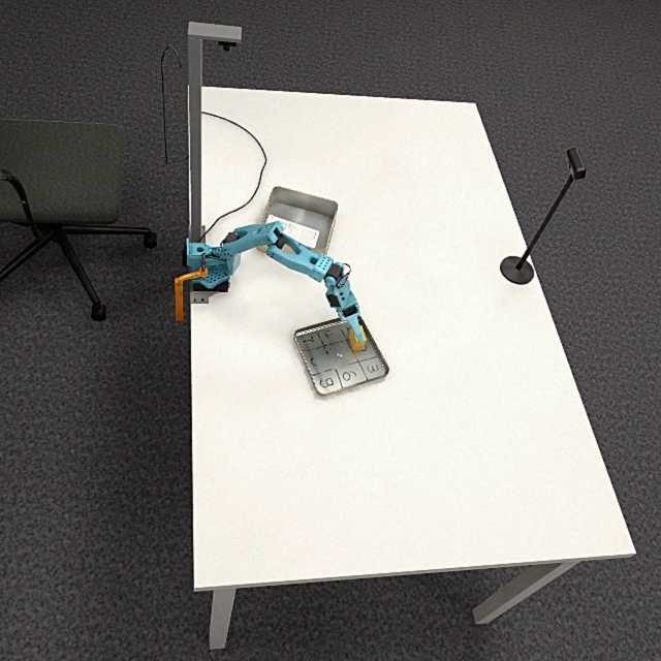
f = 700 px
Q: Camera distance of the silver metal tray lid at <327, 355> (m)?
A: 1.6
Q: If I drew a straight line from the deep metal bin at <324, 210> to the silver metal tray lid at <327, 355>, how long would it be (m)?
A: 0.4
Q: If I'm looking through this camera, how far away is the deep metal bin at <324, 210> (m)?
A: 1.8
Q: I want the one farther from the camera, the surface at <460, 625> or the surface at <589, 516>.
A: surface at <460, 625>
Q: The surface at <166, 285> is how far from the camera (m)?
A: 2.5
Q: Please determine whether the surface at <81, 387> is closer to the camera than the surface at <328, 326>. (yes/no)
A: no
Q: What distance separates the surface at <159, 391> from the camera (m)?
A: 2.3
